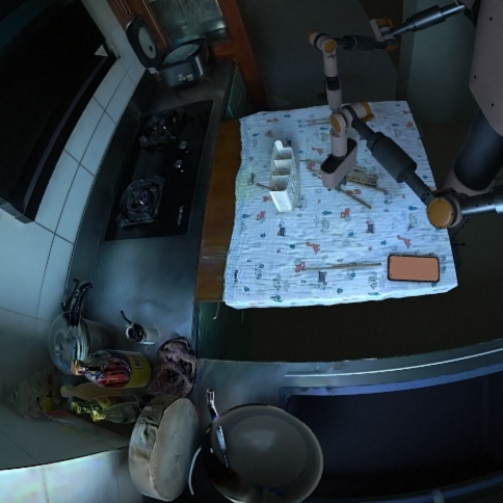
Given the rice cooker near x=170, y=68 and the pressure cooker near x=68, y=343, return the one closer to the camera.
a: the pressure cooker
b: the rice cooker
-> a: the pressure cooker
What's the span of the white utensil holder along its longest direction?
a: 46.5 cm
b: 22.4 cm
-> b: 22.4 cm
